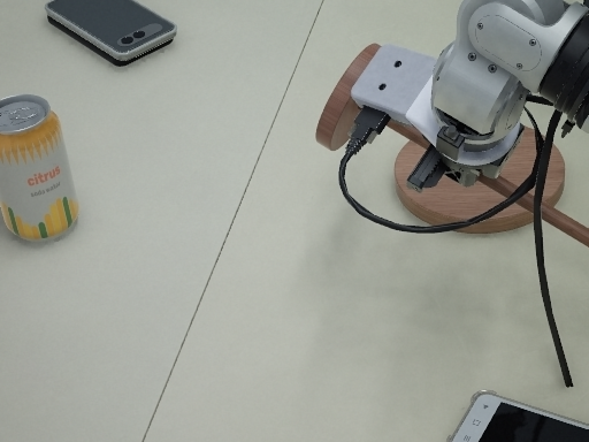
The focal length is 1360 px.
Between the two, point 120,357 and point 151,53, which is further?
point 151,53

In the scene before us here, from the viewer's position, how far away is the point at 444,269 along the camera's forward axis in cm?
109.3

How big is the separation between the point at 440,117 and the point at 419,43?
1.601 ft

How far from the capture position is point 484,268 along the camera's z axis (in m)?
1.090

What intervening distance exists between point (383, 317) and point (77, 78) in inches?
18.57

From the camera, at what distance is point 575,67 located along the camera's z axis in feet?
2.617

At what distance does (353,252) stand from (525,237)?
0.141m

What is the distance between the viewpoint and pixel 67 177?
1.141 m

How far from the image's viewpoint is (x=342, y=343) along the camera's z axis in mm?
1037

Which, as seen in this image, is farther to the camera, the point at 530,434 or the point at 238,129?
the point at 238,129

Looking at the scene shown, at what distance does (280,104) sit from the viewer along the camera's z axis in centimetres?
129.8

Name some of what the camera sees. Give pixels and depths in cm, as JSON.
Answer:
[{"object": "grey phone", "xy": [102, 22], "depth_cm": 140.6}]

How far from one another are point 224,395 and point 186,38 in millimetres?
514

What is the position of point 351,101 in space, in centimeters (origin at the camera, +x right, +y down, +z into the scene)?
(4.2, -8.8, 100.9)

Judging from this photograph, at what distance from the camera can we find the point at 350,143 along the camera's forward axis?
3.109 feet

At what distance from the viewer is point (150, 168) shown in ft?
4.047

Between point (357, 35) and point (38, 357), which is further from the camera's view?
point (357, 35)

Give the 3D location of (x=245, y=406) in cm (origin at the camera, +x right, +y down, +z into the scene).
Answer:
(-3.6, 13.5, 99.4)
